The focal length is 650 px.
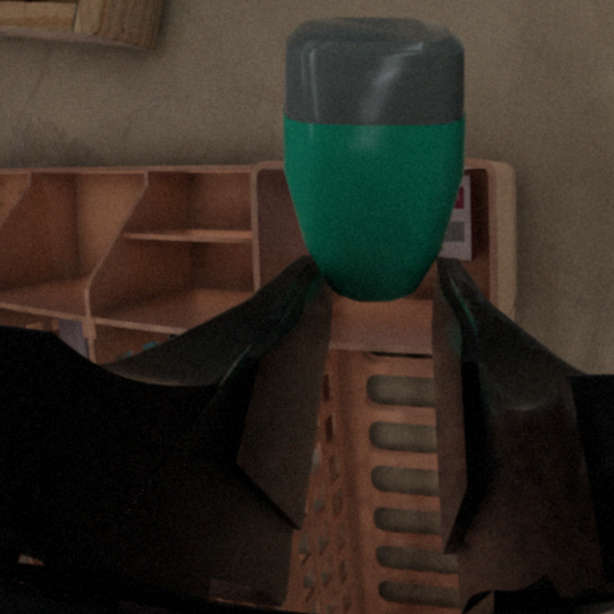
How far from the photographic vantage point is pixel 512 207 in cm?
25.7

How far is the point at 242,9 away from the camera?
30.5 cm

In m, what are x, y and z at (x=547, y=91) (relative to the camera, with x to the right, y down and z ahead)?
(0.105, -0.093, 0.259)

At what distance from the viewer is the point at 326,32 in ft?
0.340

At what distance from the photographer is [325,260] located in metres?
0.128

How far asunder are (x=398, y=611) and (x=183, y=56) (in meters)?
0.324

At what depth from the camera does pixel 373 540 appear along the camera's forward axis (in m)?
0.336

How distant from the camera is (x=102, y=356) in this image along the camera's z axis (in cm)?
27.2

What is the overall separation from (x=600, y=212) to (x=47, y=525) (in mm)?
271

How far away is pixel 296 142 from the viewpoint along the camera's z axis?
0.365 feet

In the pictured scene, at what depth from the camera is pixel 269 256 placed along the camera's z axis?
236 millimetres

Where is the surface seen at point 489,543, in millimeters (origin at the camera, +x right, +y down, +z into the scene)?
(21, 31, 77)

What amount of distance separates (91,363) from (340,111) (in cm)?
7.2
